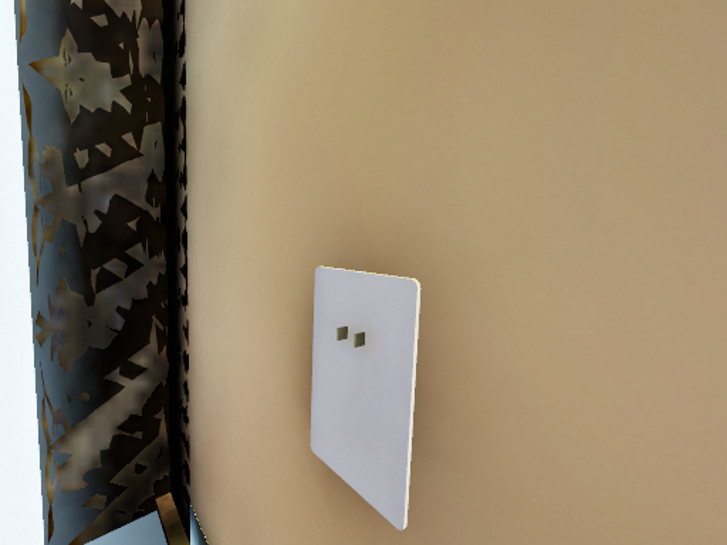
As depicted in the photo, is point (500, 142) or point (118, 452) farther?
point (118, 452)

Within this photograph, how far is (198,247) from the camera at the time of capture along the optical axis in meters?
0.342

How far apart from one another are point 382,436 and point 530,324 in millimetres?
85

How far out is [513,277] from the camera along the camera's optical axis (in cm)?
9.7

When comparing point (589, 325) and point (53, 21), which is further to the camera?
point (53, 21)

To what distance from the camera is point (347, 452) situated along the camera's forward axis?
0.518 feet

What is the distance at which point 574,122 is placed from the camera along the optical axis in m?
0.084

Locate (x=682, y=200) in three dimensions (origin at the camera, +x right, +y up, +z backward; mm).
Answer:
(72, 16, -70)

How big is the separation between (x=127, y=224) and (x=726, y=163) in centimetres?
54.0

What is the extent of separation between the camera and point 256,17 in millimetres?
221

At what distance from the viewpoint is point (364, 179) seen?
14.5cm

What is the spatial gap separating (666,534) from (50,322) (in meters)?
0.553

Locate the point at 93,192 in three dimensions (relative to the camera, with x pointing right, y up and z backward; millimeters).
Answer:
(-348, 103, -396)

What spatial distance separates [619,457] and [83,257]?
1.756 feet

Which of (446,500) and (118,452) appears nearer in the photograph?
(446,500)

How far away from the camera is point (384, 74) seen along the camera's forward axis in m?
0.134

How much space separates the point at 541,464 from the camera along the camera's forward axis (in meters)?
0.093
